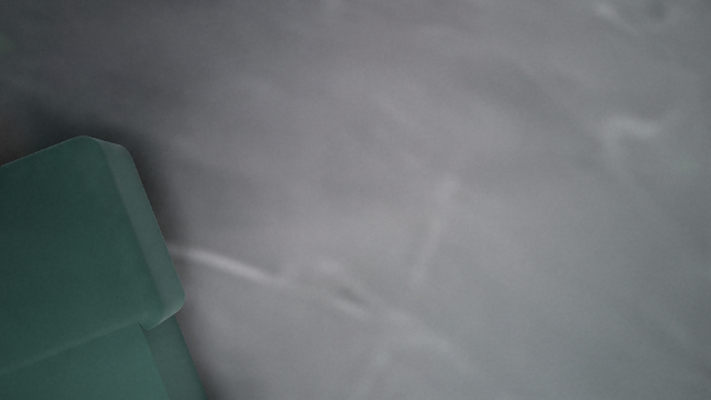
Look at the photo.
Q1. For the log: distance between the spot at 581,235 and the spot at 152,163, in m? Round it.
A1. About 0.10 m, straight-line.

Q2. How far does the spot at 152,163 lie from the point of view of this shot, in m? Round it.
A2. Somewhere near 0.17 m.

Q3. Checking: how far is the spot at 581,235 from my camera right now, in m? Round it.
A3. About 0.18 m from the camera.

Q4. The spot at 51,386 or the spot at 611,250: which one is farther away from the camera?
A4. I'd go with the spot at 611,250.

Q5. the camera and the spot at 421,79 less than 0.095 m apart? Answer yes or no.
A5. no

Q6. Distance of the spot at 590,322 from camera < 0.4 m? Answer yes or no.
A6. yes

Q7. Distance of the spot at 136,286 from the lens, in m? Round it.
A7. Estimated at 0.15 m.

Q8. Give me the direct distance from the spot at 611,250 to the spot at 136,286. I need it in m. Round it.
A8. Looks like 0.10 m.

